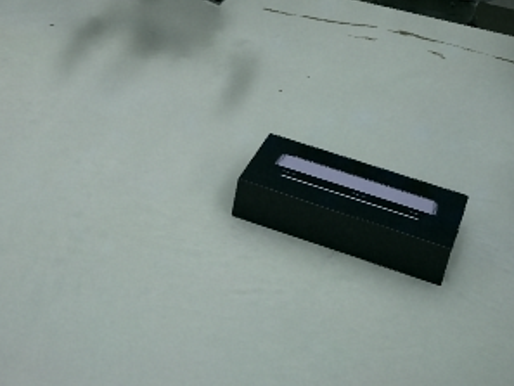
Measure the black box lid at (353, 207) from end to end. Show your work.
Real span ≈ 11.0 cm
Edges: (244, 170), (454, 241)
Apparent span = sqrt((454 - 244)^2 + (241 - 170)^2) = 222 px
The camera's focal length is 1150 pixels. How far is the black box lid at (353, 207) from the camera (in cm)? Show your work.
Depth = focal length * real span / apparent span = 1150 * 11.0 / 222 = 57.0 cm
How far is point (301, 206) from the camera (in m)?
0.57
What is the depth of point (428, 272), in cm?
56.4
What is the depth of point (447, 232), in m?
0.57
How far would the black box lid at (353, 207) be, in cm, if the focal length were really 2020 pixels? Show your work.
Depth = focal length * real span / apparent span = 2020 * 11.0 / 222 = 100.1 cm
